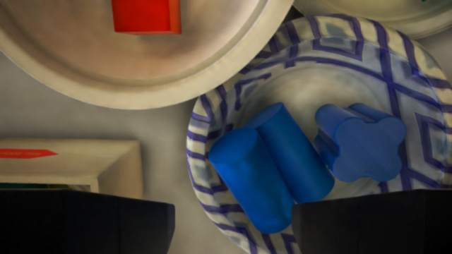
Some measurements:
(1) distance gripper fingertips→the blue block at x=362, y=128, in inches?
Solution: 3.1 inches
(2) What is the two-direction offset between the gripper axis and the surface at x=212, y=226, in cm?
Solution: left by 1.3 centimeters; down by 4.2 centimeters
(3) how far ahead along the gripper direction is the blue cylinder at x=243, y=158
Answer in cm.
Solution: 1.9 centimeters
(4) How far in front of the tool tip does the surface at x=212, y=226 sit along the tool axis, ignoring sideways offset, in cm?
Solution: 9.2 centimeters
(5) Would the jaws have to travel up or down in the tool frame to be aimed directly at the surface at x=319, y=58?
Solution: up
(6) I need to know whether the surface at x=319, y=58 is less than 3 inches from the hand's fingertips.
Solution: no
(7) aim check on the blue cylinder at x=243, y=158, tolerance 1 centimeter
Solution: no
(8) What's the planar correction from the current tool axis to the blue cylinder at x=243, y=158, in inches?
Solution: right by 0.2 inches; up by 0.8 inches
